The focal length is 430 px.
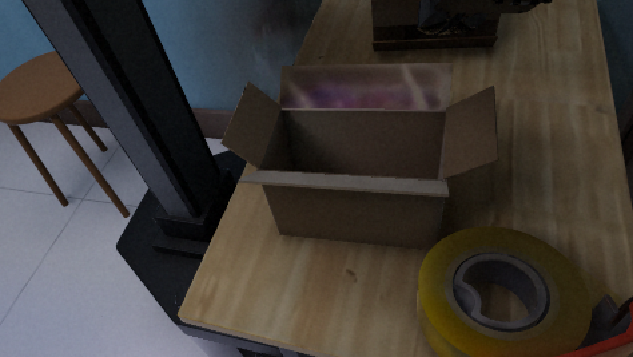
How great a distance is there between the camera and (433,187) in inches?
14.23

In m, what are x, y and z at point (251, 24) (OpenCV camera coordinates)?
(-0.202, -0.468, 1.339)

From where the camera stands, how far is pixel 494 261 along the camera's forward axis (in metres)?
0.413

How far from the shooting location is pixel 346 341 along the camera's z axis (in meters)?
0.421

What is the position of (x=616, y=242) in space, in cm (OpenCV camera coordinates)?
(29.4, 6.4, 45.7)

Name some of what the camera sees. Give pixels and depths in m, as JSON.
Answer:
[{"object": "brown cardboard box", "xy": [325, 129], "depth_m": 0.496}, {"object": "tape dispenser", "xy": [557, 304], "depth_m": 0.373}]

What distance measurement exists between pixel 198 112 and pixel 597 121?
1.384m

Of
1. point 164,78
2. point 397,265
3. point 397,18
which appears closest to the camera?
point 397,265

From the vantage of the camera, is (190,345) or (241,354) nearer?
(241,354)

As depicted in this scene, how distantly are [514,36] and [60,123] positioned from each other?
1.224 metres

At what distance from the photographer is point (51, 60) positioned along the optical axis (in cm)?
138.9

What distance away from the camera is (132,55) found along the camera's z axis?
28.40 inches

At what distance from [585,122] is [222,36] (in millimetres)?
1107

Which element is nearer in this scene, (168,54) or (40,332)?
(40,332)

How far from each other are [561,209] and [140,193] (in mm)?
1480

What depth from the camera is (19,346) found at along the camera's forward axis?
4.154 ft

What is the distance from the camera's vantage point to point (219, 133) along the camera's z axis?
173.8cm

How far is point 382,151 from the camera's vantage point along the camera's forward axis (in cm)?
50.8
